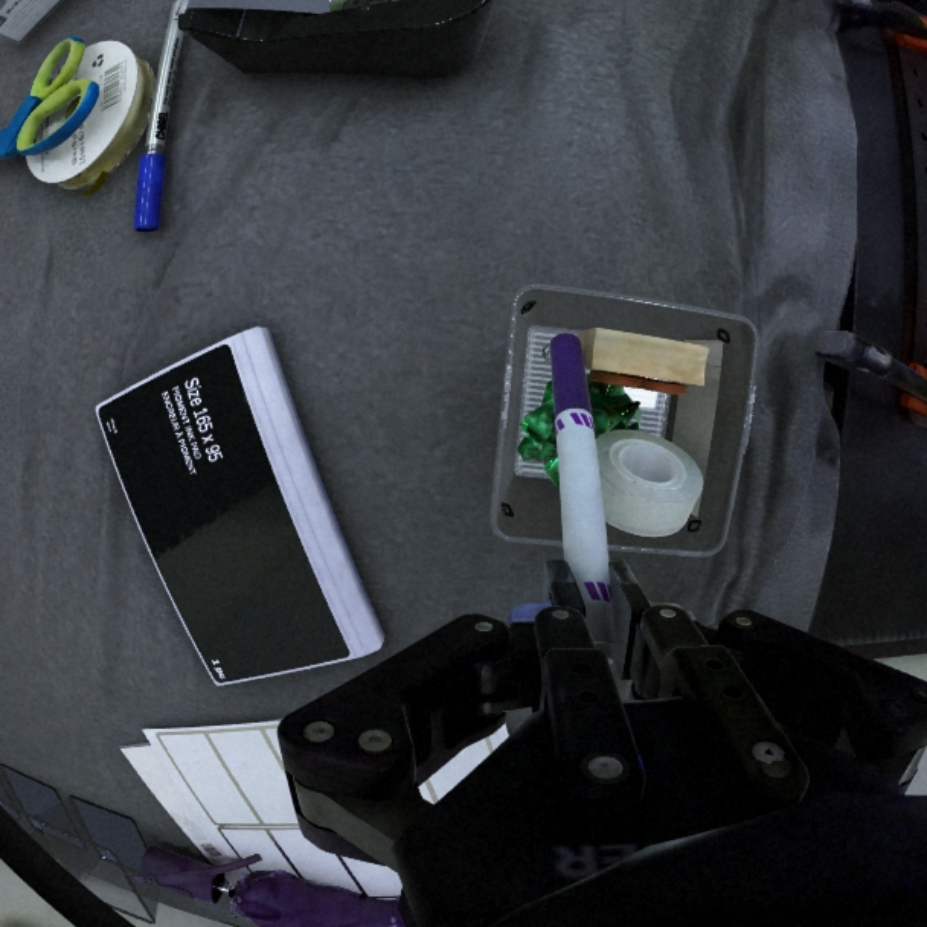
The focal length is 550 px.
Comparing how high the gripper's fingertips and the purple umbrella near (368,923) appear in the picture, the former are higher.
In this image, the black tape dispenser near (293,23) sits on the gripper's left.
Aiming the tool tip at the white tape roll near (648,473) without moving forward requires 4.4 cm to the right and 1.9 cm up.
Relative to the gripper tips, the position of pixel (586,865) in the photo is lower.
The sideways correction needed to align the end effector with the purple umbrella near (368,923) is 13.0 cm to the left.
